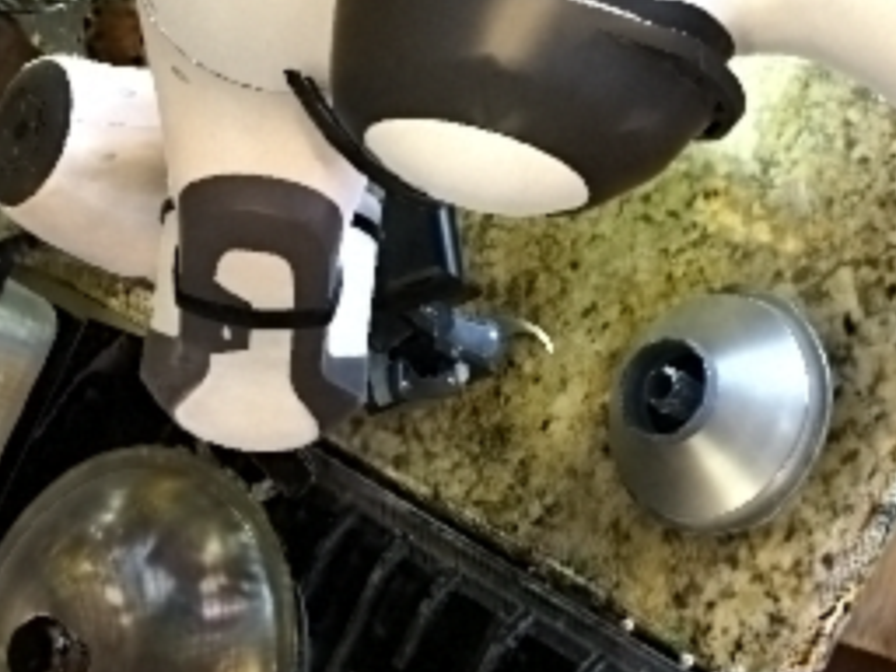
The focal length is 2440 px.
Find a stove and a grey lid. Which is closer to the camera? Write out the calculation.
Stove: pixel (348, 491), depth ≈ 148.3 cm
Grey lid: pixel (722, 449), depth ≈ 128.7 cm
Compare the depths: 128.7 < 148.3
Closer to the camera: grey lid
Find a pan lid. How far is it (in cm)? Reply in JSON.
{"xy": [162, 624], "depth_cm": 140.7}
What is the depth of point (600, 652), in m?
1.355
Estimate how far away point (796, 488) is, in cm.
129.7
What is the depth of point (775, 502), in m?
1.301
